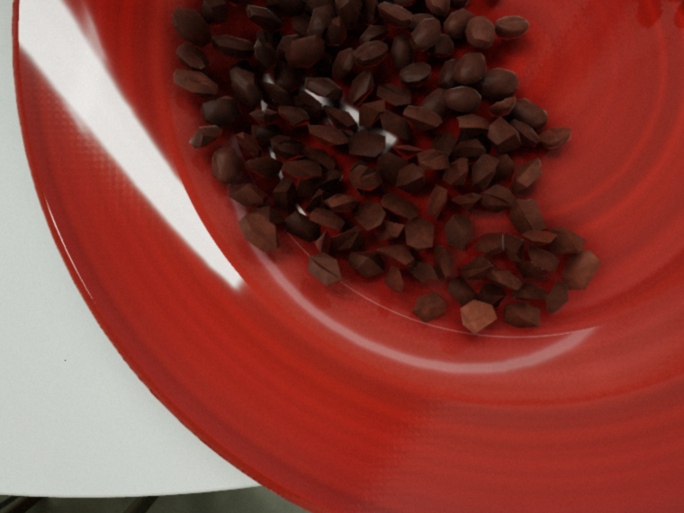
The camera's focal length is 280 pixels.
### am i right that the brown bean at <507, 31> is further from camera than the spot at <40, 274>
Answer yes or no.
No.

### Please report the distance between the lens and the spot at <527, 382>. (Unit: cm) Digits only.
6.6

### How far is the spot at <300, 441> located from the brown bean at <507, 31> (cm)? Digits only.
12.1

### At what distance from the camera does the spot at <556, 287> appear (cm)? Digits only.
7.2

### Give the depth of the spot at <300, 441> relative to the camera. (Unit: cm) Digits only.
6.7

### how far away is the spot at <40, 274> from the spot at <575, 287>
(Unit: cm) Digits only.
17.1

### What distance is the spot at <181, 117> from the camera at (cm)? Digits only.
8.6

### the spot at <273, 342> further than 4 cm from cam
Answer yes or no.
Yes.

